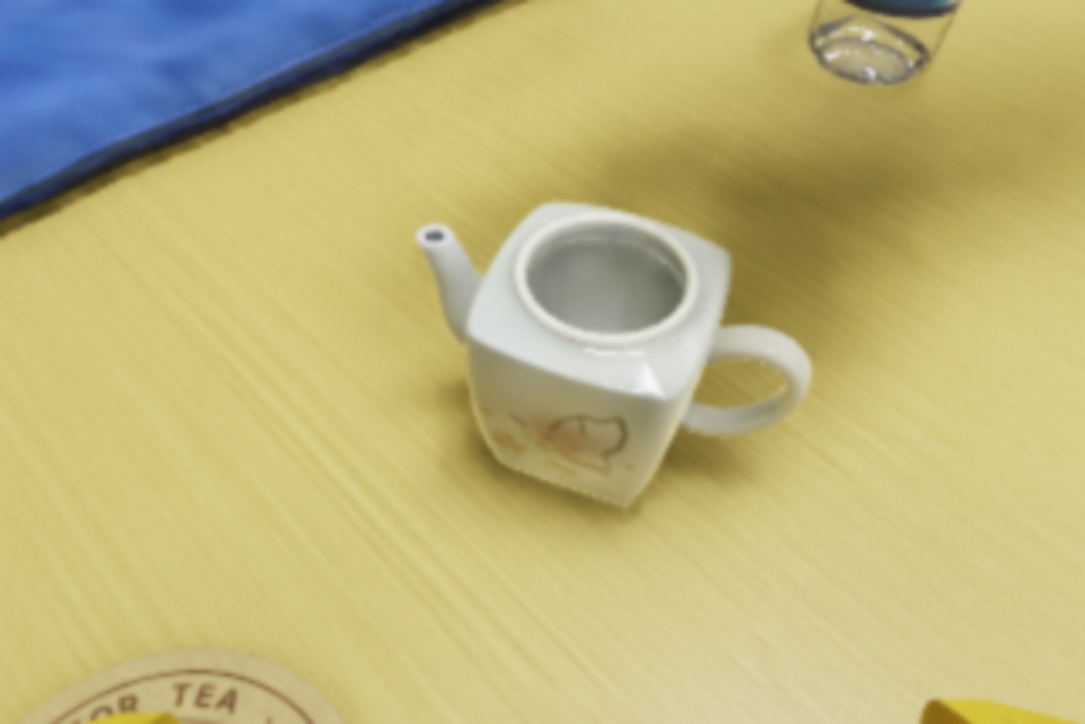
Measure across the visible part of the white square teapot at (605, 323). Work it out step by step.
Actual size ≈ 7.8 cm
Edge pixels: (469, 397), (729, 256)
Size in the image = √((729 − 469)² + (397 − 256)²) = 296 px
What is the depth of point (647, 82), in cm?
40.8
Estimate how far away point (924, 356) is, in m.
0.295
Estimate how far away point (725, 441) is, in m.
0.268
